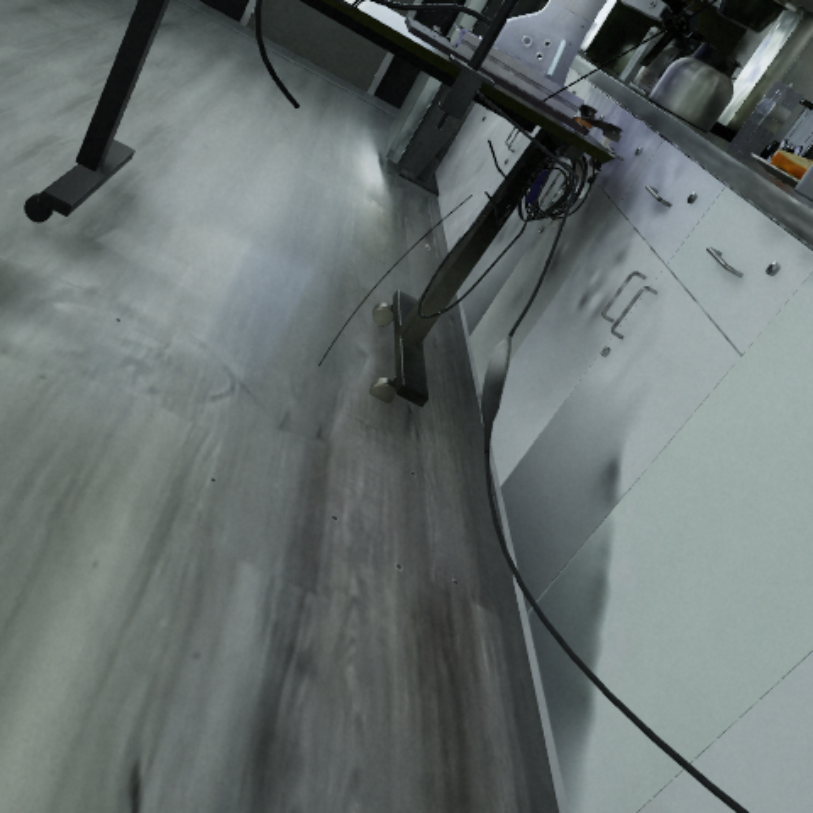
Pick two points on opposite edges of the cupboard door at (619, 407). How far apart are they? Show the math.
Actual span: about 54.7 cm
Edges: (511, 537), (702, 308)
Apparent span = sqrt((702 - 511)^2 + (537 - 308)^2) = 298 px
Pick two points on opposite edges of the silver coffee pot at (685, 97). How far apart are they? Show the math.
Actual span: about 16.4 cm
Edges: (667, 66), (729, 101)
Apparent span = sqrt((729 - 667)^2 + (101 - 66)^2) = 71 px
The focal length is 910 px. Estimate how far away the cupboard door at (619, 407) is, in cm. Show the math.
Distance = focal length * actual span / apparent span = 910 * 54.7 / 298 = 167.0 cm
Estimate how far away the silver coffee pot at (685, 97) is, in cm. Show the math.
Distance = focal length * actual span / apparent span = 910 * 16.4 / 71 = 210.2 cm
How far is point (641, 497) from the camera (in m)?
1.388
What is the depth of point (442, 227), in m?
3.980
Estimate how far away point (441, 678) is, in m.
1.476
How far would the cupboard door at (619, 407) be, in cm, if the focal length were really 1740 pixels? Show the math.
Distance = focal length * actual span / apparent span = 1740 * 54.7 / 298 = 319.4 cm
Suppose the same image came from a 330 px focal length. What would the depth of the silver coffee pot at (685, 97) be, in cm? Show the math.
Distance = focal length * actual span / apparent span = 330 * 16.4 / 71 = 76.2 cm
